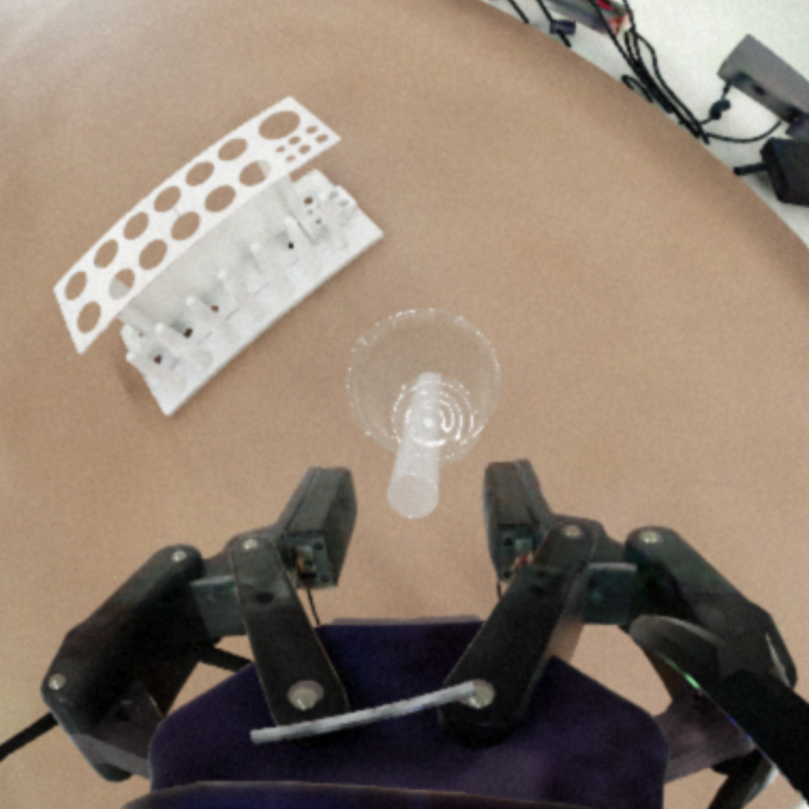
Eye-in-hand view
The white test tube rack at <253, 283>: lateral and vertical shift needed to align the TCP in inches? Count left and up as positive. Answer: +5.6, +2.9
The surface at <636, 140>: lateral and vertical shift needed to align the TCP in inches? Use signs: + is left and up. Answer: -7.7, +8.4
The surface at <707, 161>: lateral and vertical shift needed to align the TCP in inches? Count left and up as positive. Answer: -10.3, +7.7
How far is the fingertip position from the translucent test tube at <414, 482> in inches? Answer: 0.9
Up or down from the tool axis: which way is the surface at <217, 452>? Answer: down
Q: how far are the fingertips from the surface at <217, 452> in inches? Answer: 9.1
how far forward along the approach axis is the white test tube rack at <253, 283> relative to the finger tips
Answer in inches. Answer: 8.6
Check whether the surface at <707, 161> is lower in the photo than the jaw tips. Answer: no
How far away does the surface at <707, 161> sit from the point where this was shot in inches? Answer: 15.2
